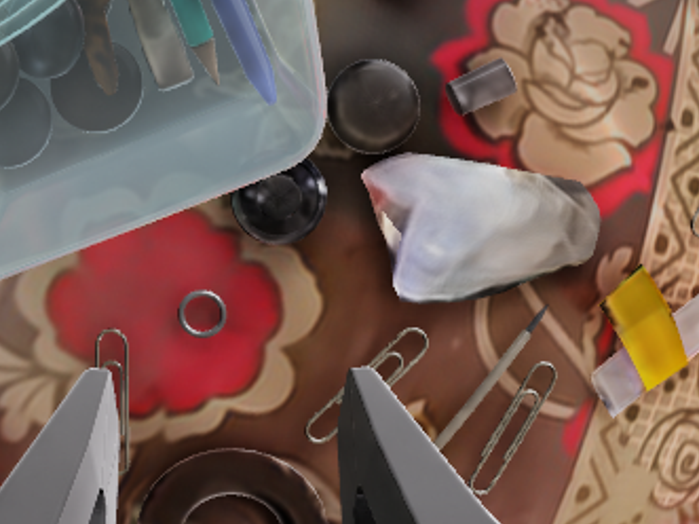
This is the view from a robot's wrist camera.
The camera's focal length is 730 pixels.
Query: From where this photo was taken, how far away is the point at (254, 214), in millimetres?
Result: Looks like 199 mm.
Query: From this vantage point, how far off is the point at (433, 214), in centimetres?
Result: Estimated at 20.5 cm.
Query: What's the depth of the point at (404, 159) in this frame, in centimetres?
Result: 20.5 cm or so.
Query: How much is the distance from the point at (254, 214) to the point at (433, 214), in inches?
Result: They're about 2.0 in apart.
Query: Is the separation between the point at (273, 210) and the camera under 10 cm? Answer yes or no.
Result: no
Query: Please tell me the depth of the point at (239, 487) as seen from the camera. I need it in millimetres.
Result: I'd estimate 199 mm.
